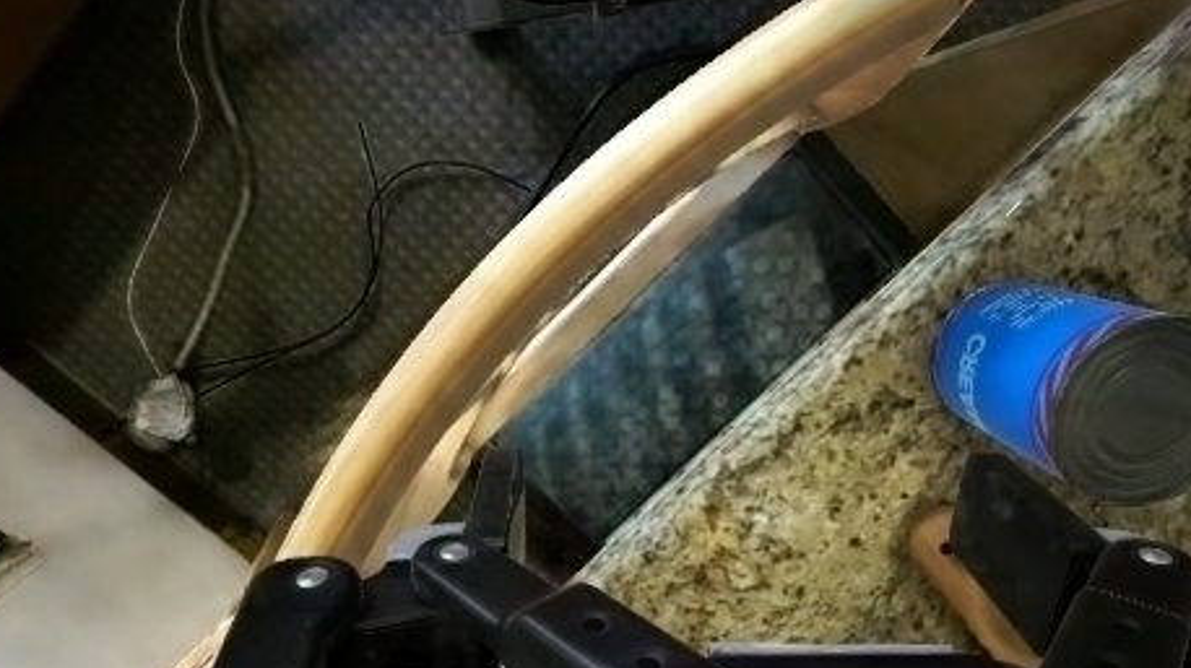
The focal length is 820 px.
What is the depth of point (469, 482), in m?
1.466
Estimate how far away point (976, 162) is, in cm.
88.7
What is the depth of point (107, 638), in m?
1.070
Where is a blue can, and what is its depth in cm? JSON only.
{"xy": [1114, 427], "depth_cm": 31.1}
